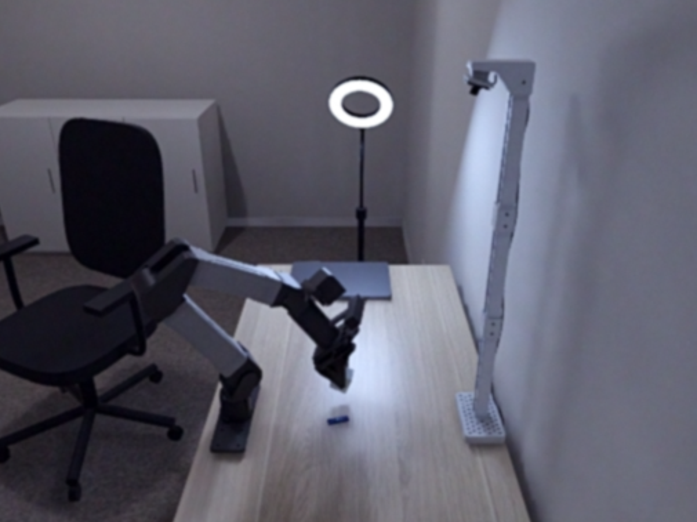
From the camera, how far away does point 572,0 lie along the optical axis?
85.0 cm

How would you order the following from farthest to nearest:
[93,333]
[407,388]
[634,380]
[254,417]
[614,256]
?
1. [93,333]
2. [407,388]
3. [254,417]
4. [614,256]
5. [634,380]

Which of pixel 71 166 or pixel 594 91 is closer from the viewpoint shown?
pixel 594 91

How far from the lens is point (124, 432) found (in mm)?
2187

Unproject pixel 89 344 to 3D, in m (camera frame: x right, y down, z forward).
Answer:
(-0.834, 0.268, 1.867)

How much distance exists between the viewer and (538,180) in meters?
1.017

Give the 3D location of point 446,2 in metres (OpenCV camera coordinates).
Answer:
(0.357, -0.940, 2.027)

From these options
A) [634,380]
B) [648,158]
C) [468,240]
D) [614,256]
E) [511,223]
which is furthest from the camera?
[468,240]

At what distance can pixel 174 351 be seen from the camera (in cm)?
263.0

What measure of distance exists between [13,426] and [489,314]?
6.534 ft

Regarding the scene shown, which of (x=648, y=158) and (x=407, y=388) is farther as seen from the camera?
(x=407, y=388)

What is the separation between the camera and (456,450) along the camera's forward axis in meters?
1.132

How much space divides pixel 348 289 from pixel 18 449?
1414 mm

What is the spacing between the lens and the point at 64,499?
1.928 meters

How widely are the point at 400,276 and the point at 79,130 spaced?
1.217 metres

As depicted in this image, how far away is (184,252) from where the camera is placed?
3.208 ft

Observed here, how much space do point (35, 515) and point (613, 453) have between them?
6.035 feet

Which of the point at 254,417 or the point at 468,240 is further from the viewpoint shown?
the point at 468,240

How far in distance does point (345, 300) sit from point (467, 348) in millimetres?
378

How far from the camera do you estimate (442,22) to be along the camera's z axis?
2.126 m

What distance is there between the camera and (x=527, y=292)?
1.090 metres

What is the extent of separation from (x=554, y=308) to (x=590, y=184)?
9.48 inches

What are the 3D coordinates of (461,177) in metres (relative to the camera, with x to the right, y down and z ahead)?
(0.351, -0.259, 1.754)
